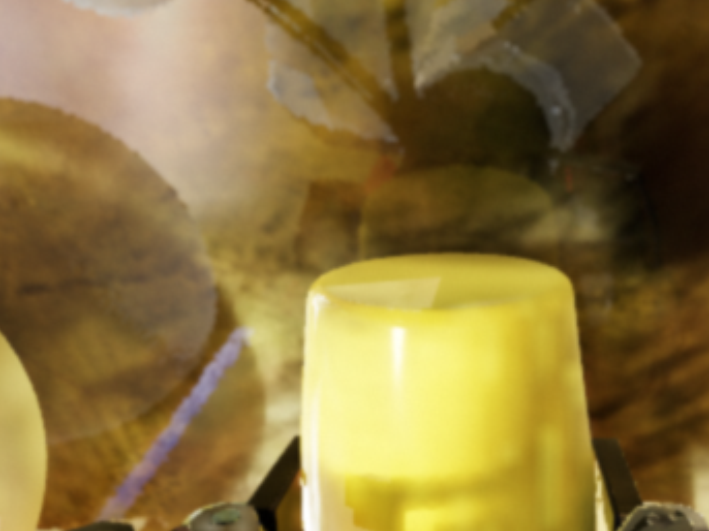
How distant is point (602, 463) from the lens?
0.141 meters

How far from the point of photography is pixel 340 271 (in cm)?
15.6

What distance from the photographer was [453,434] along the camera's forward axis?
0.400 feet

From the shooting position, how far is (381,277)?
14.9cm

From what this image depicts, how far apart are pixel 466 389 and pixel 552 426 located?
22mm

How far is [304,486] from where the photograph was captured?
0.149 metres

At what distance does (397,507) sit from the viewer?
0.126 m

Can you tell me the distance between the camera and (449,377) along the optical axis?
0.397ft

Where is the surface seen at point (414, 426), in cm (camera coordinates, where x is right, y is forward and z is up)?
(1.2, 12.3, -3.0)

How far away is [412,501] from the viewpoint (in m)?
0.125

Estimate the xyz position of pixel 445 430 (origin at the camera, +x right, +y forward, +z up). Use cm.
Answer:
(1.7, 12.2, -3.0)

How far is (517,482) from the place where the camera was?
124 millimetres

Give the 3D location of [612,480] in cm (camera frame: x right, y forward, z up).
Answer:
(5.5, 13.3, -4.6)
